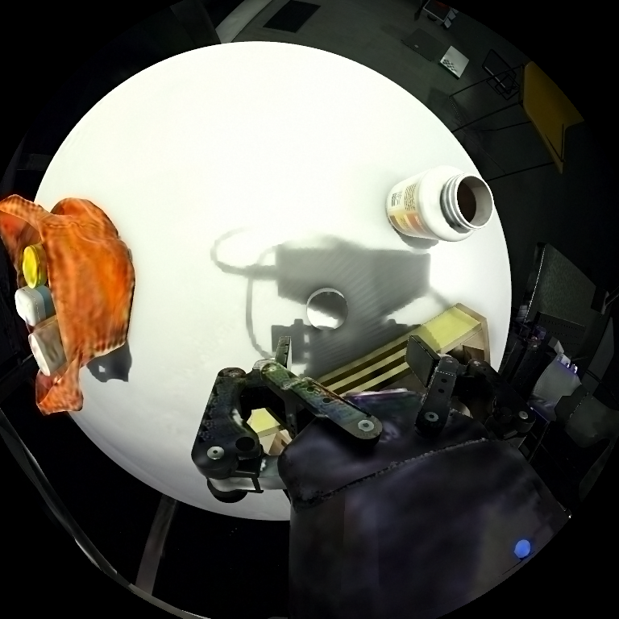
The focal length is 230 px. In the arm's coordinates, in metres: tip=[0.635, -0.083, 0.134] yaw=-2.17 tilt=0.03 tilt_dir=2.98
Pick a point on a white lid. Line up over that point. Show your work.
White lid: pixel (323, 301)
Going straight down, the gripper lands at: (338, 317)
Offset right in the picture: about -0.015 m
Offset up in the picture: about 0.016 m
Picture right, in the arm's axes = (cos(yaw), sin(yaw)) = (cos(-2.17), sin(-2.17)) = (-0.564, -0.826)
Picture up, in the arm's axes = (-sin(yaw), cos(yaw)) = (0.826, -0.564)
Move = offset right * picture right + offset up * picture up = -0.015 * (-0.564, -0.826) + 0.016 * (0.826, -0.564) = (0.022, 0.003) m
Goal = tip + move = (0.635, -0.083) + (0.022, 0.003) = (0.657, -0.080) m
Distance to move = sqrt(0.022^2 + 0.003^2) = 0.022 m
Lined up before the move (within 0.02 m)? 0.022 >= 0.02, so no
